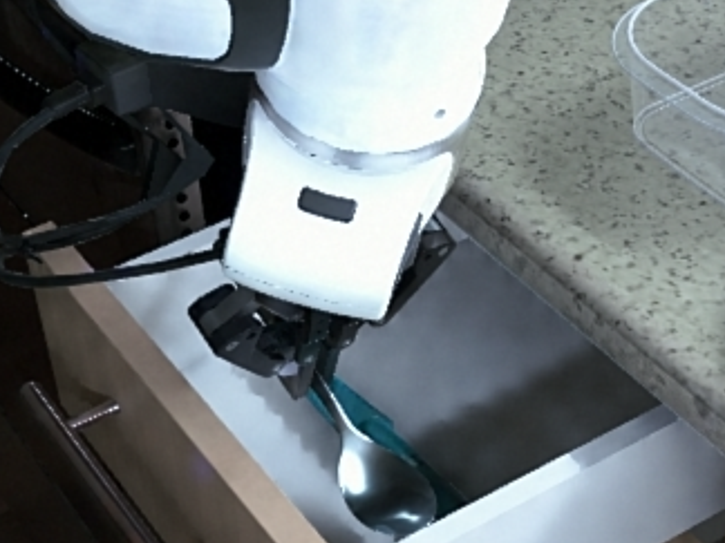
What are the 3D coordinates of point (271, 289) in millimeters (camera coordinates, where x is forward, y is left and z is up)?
(599, 34, -7)

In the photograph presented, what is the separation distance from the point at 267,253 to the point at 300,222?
0.017 m

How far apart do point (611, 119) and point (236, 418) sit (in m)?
0.250

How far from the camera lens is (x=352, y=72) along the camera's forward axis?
565mm

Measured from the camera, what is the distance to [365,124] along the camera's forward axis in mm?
587

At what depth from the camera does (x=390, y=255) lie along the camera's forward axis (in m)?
0.596

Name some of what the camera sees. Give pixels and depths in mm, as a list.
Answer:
- spoon (406, 510): 767 mm

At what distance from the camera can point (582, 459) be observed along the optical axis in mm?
728

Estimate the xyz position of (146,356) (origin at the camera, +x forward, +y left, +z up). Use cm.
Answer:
(76.6, 10.3, -4.0)

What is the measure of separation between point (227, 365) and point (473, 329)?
13.9 centimetres

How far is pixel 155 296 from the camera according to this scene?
2.805ft

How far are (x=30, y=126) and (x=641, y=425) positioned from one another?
0.304 metres

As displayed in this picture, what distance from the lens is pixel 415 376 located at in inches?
34.80

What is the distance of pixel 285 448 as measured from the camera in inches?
33.29

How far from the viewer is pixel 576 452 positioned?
731 millimetres
